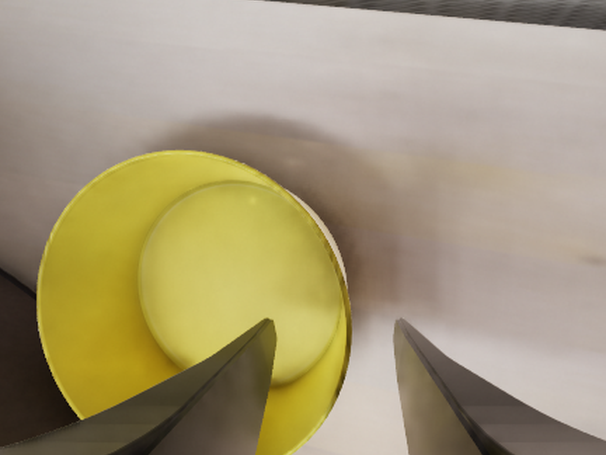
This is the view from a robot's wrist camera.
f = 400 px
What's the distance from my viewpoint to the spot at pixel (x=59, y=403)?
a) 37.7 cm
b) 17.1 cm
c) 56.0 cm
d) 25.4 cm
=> b)
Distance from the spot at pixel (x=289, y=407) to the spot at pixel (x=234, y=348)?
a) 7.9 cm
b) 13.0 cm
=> a)
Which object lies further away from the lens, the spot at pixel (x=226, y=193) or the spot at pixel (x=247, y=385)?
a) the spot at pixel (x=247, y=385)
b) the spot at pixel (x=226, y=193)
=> b)
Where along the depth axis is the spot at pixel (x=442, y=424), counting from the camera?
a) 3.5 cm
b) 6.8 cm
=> b)
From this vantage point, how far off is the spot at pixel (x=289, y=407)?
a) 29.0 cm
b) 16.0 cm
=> b)
